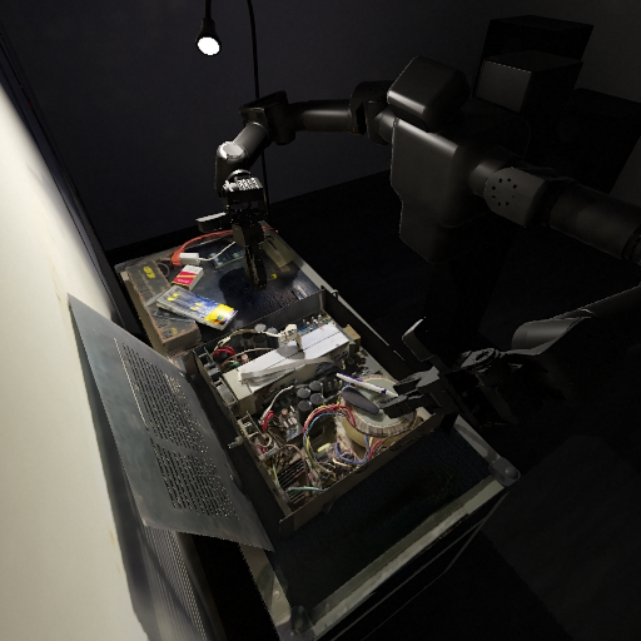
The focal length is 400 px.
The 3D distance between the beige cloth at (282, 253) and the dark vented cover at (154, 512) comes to 3.3 feet.
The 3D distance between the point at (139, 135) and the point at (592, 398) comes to 9.1 feet.
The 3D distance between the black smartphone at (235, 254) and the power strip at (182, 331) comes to 1.3 feet.
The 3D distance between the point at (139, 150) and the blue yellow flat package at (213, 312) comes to 6.0 feet.
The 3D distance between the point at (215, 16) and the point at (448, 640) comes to 9.8 feet.
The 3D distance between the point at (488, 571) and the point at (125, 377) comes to 4.4 feet.
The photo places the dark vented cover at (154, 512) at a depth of 1.5 feet.
